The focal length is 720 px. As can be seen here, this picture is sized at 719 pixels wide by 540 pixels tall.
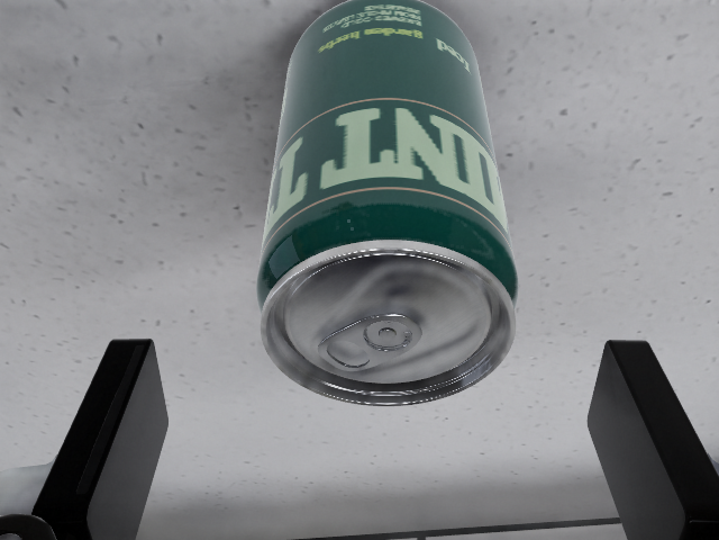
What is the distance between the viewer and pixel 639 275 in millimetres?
290

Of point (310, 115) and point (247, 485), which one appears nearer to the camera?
point (310, 115)

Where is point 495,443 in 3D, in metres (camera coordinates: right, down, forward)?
(0.074, 0.094, 0.390)

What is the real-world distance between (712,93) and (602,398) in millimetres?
148

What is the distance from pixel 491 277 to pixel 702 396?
265 millimetres

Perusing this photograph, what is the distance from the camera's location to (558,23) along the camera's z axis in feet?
0.694

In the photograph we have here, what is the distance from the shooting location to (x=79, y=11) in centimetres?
21.1

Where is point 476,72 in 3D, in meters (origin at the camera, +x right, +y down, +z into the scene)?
(0.032, -0.054, 0.198)

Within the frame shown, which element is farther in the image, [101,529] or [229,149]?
[229,149]

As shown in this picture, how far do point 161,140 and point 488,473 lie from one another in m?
0.273

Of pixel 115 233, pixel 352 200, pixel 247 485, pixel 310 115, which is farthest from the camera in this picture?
pixel 247 485

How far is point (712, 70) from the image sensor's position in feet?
0.730

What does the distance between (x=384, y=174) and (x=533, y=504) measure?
1.166ft

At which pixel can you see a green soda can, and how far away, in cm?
[339,290], 14.5 cm

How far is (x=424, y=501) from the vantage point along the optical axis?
1.447 ft

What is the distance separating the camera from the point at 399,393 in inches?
6.76

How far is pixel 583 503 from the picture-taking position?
441 millimetres

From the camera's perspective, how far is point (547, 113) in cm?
23.5
